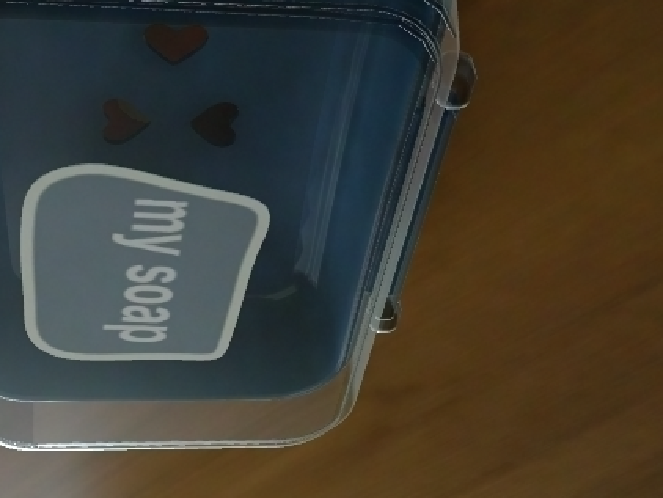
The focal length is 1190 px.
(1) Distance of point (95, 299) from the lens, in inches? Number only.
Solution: 7.9
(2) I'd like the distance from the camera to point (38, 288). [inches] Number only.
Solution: 7.7
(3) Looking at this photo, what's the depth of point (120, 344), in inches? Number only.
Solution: 8.3
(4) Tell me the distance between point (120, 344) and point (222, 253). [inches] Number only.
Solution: 1.2
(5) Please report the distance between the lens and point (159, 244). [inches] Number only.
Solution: 7.5
